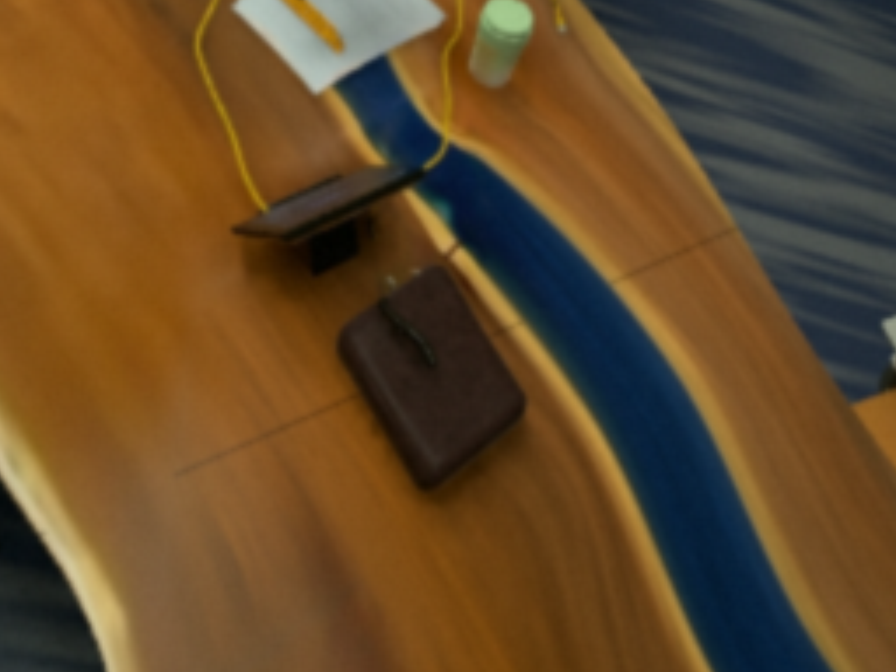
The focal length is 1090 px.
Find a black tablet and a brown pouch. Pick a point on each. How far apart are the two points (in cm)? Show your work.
Black tablet: at (323, 218), depth ≈ 151.1 cm
Brown pouch: at (456, 365), depth ≈ 159.6 cm
Difference across the image ≈ 26.7 cm
Depth difference = 159.6 - 151.1 = 8.5 cm
Total distance = √(difference across the image² + depth difference²) = √(26.7² + 8.5²) = 28.0 cm
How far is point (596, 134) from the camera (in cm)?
196.8
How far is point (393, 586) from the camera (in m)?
1.503
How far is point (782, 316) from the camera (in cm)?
191.5
